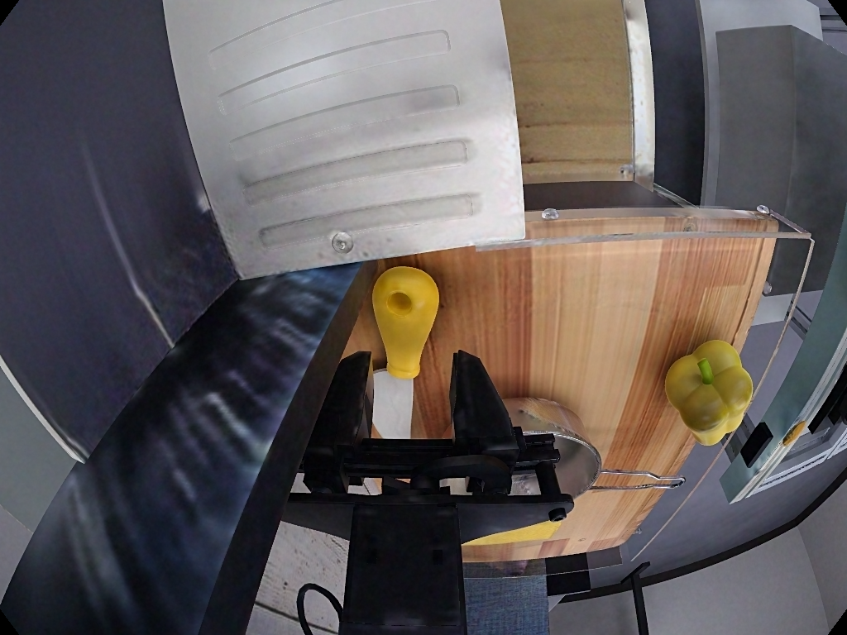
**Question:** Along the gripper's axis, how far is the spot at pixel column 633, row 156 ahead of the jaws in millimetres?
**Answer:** 94 mm

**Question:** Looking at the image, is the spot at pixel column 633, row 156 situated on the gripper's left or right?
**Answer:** Right

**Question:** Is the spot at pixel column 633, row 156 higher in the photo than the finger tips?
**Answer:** Yes

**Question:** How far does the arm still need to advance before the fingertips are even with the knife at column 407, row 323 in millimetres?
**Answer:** 6 mm

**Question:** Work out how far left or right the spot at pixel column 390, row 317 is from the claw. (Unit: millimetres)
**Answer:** 8 mm left

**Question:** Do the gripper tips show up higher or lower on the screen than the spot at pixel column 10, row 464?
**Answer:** Higher

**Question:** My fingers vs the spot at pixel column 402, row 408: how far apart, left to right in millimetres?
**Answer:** 7 mm left

